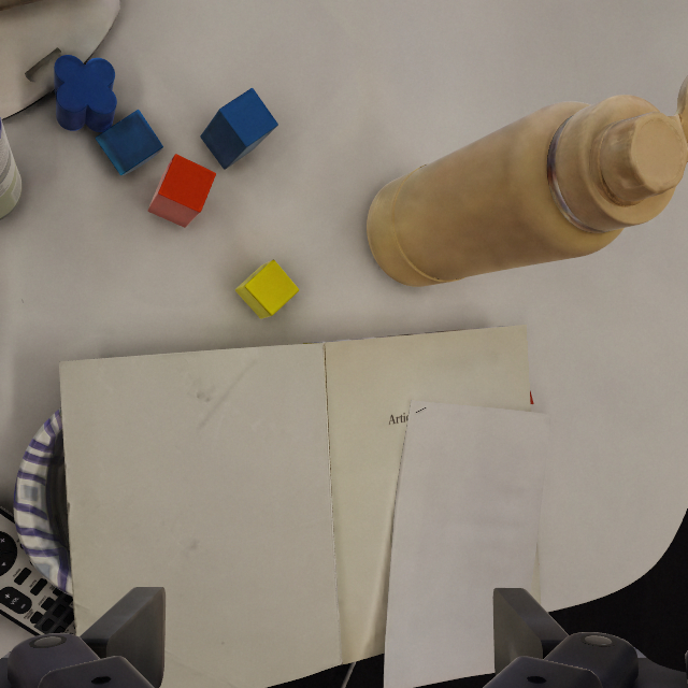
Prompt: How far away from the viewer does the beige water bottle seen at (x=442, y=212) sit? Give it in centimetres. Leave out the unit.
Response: 43.3

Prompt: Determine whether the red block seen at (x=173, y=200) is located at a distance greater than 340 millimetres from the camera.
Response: yes

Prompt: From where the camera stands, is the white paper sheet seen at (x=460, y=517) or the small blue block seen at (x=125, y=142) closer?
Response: small blue block

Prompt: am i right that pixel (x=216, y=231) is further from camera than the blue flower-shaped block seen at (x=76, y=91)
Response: yes

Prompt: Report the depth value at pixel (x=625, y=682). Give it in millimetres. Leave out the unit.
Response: 99

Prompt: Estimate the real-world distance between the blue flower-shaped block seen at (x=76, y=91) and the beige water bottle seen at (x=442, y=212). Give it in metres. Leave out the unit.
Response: 0.246

